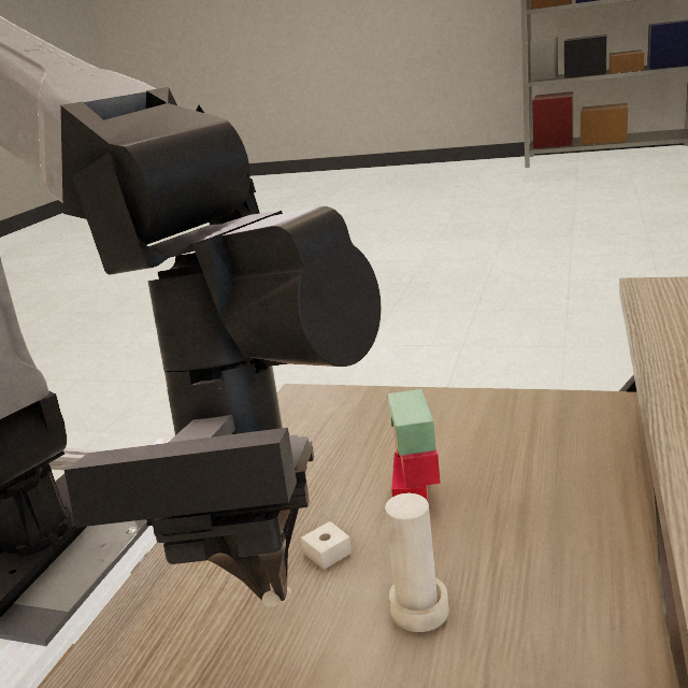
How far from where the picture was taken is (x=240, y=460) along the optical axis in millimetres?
292

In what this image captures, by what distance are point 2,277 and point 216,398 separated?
27.7 cm

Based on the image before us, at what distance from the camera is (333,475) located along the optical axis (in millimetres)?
702

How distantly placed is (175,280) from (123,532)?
1.287ft

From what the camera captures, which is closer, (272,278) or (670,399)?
(272,278)

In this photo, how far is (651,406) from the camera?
49.5cm

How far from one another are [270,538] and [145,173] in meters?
0.178

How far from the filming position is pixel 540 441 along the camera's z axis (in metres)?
0.714

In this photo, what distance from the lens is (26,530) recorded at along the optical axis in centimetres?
62.5

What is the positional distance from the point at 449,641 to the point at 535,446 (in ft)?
0.854

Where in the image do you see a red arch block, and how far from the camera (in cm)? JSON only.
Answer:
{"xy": [428, 474], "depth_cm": 61.1}

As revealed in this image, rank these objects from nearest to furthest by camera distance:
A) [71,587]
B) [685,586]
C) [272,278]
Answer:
[272,278] → [685,586] → [71,587]

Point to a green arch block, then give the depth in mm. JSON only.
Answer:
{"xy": [406, 405], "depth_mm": 626}

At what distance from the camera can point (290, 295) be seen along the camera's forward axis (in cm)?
30.6

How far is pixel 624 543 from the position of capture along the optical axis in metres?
0.565

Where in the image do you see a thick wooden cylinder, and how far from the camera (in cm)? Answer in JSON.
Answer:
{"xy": [409, 584], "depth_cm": 49.7}

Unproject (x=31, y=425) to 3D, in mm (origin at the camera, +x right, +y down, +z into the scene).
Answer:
(-255, 66, 592)

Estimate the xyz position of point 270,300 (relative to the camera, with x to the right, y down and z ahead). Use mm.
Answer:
(-32, -19, 314)

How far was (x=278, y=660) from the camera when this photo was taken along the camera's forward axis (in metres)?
0.499

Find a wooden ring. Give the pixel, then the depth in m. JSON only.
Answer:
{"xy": [412, 625], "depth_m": 0.504}

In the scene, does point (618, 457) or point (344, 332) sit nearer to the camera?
point (344, 332)
